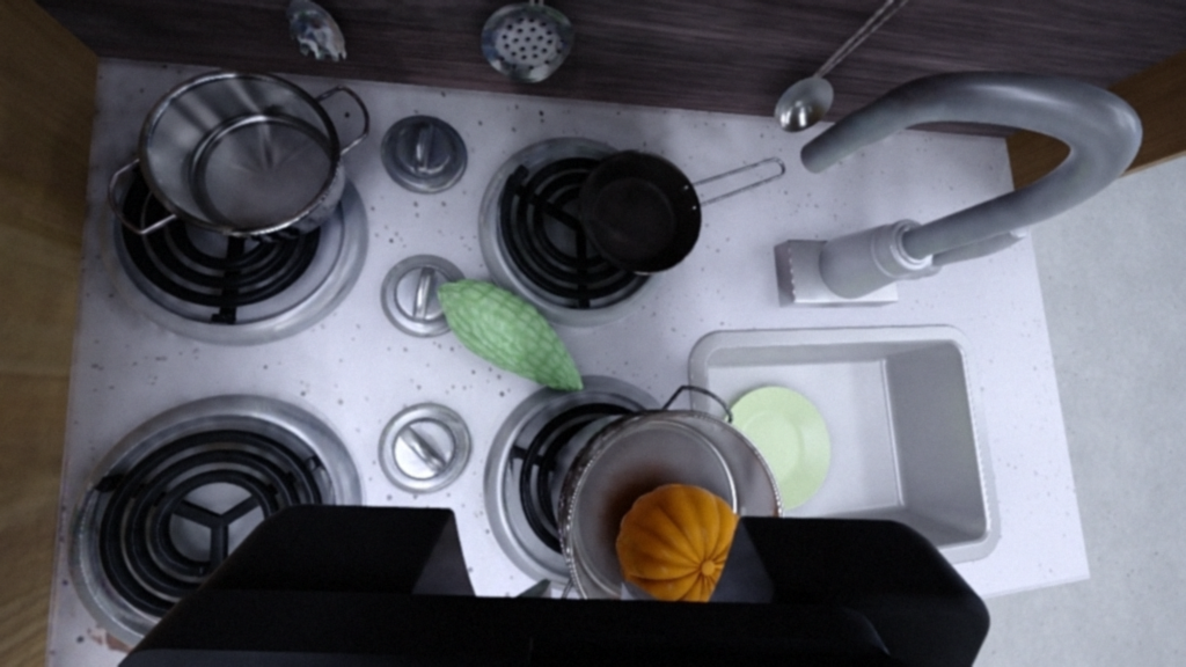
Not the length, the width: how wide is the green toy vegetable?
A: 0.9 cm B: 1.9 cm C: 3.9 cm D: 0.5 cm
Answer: C
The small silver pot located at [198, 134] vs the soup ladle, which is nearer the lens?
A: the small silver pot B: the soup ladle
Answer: A
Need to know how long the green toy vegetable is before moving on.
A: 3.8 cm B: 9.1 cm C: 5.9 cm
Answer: B
